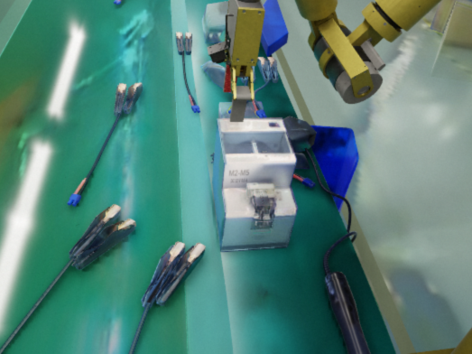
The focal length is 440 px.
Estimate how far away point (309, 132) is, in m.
1.04
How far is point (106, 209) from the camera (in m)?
0.83
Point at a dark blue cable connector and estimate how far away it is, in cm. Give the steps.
Location: (178, 271)
Edges: (158, 263), (182, 283)
Span in the image = sqrt((182 - 158)^2 + (283 - 263)^2) = 31 px
Physical span ≈ 5.2 cm
Depth = focal length * physical span / span in the image = 440 * 5.2 / 31 = 73.8 cm
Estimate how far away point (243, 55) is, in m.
0.69
